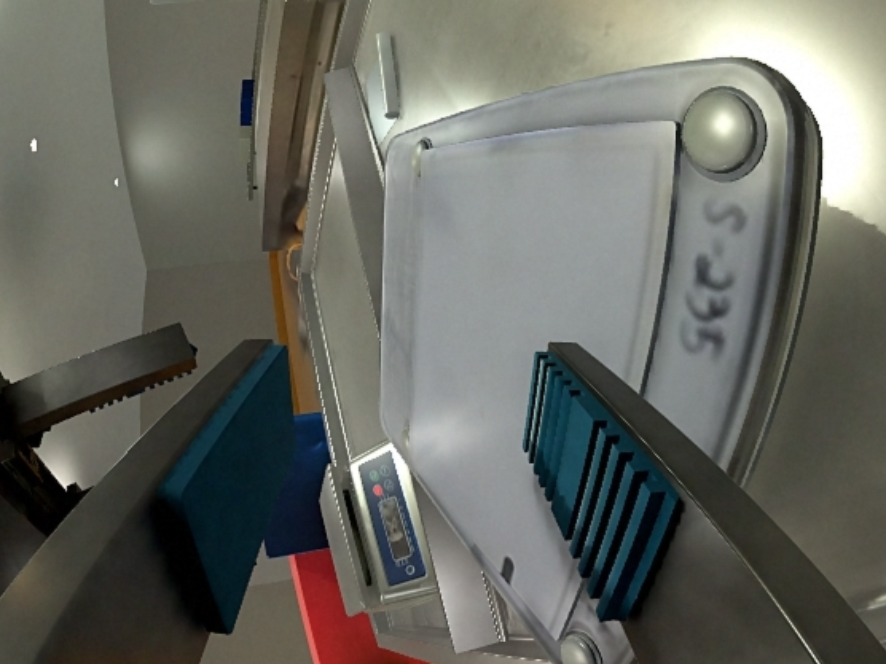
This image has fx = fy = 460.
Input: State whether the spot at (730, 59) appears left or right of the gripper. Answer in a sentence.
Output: The spot at (730, 59) lies to the gripper's right.
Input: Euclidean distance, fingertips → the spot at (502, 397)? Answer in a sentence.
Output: Right now, the spot at (502, 397) is 12.0 cm from the gripper tips.
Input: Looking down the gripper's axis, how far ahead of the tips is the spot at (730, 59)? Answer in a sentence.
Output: The spot at (730, 59) lies ahead of the gripper tips, along the gripper axis, by 2.2 cm.
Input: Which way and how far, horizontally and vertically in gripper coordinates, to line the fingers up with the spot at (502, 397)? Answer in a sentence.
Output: In the tool frame, pointing the fingers straight at the spot at (502, 397) calls for a shift of 4.3 cm to the right and 4.5 cm down.
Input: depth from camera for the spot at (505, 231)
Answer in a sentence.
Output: The camera's distance to the spot at (505, 231) comes out to 17.7 cm.
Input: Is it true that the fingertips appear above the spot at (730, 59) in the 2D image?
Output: No.
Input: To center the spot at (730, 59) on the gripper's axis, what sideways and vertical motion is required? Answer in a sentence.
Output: In the gripper's own frame, pointing the fingers straight at the spot at (730, 59) calls for a shift of 8.2 cm to the right and 8.4 cm up.
